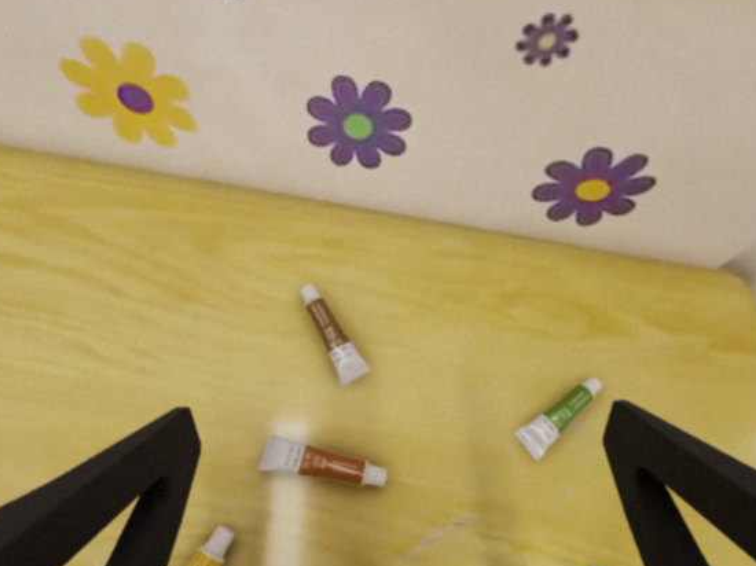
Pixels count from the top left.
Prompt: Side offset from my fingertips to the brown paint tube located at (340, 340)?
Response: The horizontal offset in the image from the tool tip to the brown paint tube located at (340, 340) is 3.3 cm to the left.

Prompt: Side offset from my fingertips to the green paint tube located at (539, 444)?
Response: The horizontal offset in the image from the tool tip to the green paint tube located at (539, 444) is 8.2 cm to the right.

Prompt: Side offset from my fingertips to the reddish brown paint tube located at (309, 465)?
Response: The horizontal offset in the image from the tool tip to the reddish brown paint tube located at (309, 465) is 4.5 cm to the left.

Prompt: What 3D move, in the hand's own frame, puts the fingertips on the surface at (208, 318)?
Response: Measured from the fingertips in the end effector's frame, the surface at (208, 318) lies 11.2 cm to the left, 6.0 cm down and 14.6 cm forward.

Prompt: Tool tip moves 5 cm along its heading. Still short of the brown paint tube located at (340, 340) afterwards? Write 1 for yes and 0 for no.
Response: 1

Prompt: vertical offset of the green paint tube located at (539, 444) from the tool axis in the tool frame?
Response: In the end effector frame, the vertical misalignment between the approach axis and the green paint tube located at (539, 444) is 12.0 cm down.

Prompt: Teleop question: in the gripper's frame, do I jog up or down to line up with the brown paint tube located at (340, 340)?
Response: In the end effector's frame, pointing straight at the brown paint tube located at (340, 340) requires the gripper to move down.

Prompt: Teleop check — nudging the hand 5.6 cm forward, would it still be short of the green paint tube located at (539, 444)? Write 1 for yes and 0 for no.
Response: 1

